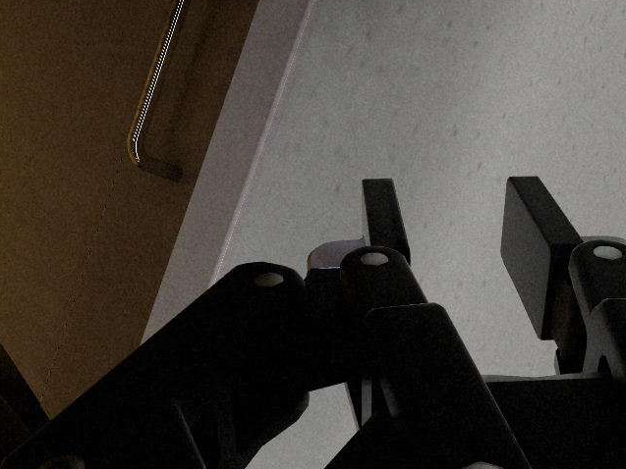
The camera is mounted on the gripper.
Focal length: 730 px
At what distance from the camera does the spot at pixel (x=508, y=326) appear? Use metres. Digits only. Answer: 0.380
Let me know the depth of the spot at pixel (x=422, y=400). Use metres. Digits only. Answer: 0.085
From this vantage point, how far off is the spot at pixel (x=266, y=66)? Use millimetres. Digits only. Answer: 279
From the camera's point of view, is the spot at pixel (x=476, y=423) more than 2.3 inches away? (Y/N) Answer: Y
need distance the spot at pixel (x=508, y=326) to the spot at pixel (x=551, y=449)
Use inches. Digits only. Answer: 11.9
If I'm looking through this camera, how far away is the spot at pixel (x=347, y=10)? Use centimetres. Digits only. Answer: 27.6
